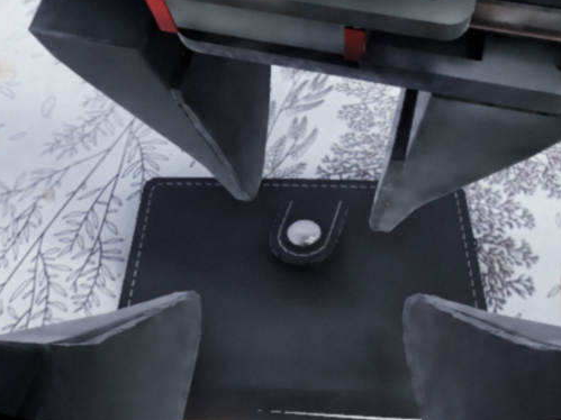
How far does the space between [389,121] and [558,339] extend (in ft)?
0.54

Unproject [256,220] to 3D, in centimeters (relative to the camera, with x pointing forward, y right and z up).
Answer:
(17.5, -0.7, -0.3)

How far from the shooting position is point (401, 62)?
0.07 metres

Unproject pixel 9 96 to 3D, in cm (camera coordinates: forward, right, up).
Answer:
(23.6, -11.4, 4.8)

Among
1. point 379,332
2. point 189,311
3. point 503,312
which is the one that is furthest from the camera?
point 503,312

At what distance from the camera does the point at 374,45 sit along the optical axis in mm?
76

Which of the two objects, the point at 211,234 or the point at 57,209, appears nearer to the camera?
the point at 211,234

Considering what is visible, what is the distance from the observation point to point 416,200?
12.1cm

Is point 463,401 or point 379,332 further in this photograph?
point 379,332

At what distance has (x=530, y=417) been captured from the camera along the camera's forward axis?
0.214ft

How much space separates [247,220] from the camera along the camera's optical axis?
175 millimetres

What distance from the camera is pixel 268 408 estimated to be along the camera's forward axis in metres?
0.15

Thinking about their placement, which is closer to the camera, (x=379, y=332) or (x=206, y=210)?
(x=379, y=332)

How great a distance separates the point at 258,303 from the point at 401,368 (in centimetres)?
4.3

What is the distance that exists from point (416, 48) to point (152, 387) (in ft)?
0.22

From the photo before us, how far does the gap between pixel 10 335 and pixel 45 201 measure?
147mm

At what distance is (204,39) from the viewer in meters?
0.08

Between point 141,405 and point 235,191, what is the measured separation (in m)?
0.07

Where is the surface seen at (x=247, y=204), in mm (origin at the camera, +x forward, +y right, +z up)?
(179, -10, 2)

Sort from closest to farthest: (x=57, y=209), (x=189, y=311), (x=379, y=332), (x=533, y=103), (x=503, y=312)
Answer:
(x=533, y=103)
(x=189, y=311)
(x=379, y=332)
(x=503, y=312)
(x=57, y=209)

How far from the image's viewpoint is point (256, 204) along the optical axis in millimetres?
179

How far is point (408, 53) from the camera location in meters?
0.07

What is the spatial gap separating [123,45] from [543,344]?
74 millimetres
